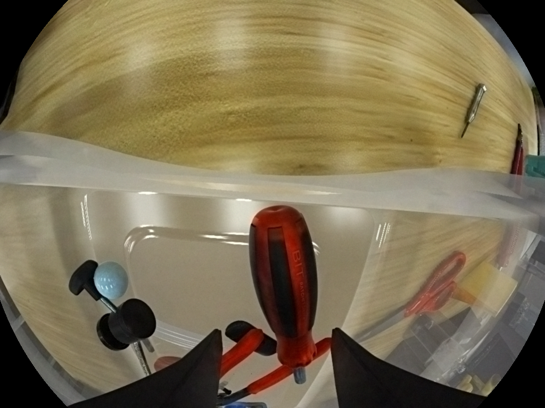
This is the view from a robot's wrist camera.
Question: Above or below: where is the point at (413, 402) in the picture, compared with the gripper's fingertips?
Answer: In the picture, the point at (413, 402) is below the gripper's fingertips.

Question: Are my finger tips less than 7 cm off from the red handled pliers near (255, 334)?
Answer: yes

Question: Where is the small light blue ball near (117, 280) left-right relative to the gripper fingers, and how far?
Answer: 4 in left.

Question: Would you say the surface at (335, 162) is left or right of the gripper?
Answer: Right, as far as I can tell.

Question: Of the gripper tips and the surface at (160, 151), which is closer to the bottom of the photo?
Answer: The gripper tips are closer to the bottom edge than the surface at (160, 151).

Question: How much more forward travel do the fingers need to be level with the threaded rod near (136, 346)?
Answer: 2 in from the fingertips.

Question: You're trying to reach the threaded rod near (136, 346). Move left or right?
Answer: Left, that's it.

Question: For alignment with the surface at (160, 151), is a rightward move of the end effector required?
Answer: no

